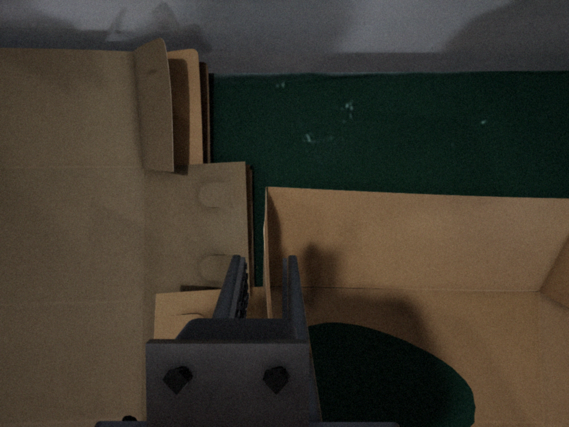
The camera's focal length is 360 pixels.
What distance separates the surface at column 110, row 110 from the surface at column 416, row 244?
26.2 cm
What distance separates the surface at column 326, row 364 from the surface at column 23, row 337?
24.0 cm
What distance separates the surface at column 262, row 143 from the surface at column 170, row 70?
9.2 cm
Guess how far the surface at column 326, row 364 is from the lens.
29.7 cm
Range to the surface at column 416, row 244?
28.1 cm
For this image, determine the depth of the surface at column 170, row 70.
28.7 cm
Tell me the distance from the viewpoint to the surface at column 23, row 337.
28.3 cm
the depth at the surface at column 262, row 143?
31.1 cm
